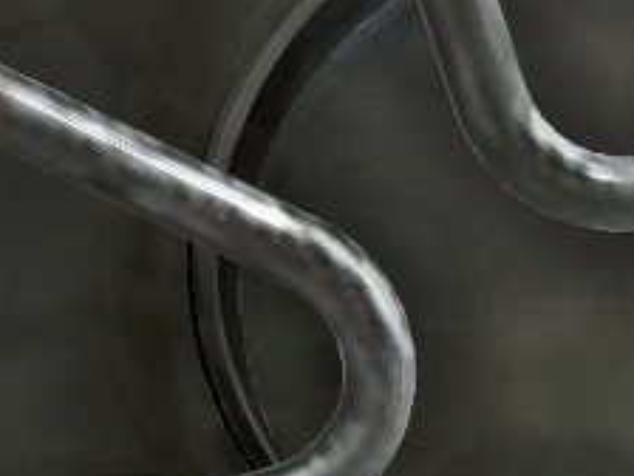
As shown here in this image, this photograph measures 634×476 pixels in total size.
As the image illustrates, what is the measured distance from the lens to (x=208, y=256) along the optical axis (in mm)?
265

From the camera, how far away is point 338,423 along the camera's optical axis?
21.8 centimetres

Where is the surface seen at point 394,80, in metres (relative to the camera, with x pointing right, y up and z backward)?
(0.008, 0.017, -0.233)

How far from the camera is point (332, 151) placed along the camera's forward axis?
23.5cm

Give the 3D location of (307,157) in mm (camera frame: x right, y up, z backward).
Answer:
(-1, 9, -236)

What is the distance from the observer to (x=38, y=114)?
0.692ft

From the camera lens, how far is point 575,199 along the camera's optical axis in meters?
0.21

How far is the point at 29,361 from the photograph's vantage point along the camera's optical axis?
0.28 meters

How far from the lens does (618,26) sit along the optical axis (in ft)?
0.76

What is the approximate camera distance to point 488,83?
208mm

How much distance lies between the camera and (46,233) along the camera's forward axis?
273 millimetres
